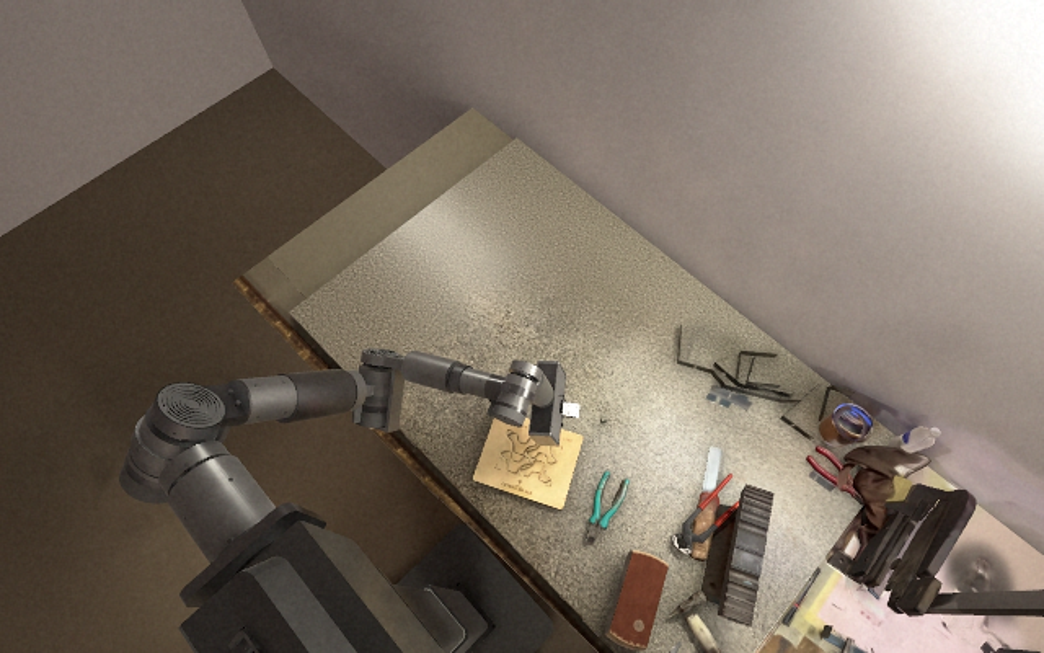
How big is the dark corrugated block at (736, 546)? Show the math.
Physical span ≈ 25.6 cm
Edges: (724, 618), (748, 485)
Span in pixels = √((748 - 724)² + (618 - 485)²) = 135 px
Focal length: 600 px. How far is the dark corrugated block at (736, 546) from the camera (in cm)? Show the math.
Distance from the camera = focal length × physical span / span in pixels = 600 × 25.6 / 135 = 113.8 cm
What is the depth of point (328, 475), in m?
2.292
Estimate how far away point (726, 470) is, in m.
1.340
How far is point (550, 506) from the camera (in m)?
1.302
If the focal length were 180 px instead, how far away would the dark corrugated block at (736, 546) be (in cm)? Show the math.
Distance from the camera = focal length × physical span / span in pixels = 180 × 25.6 / 135 = 34.1 cm
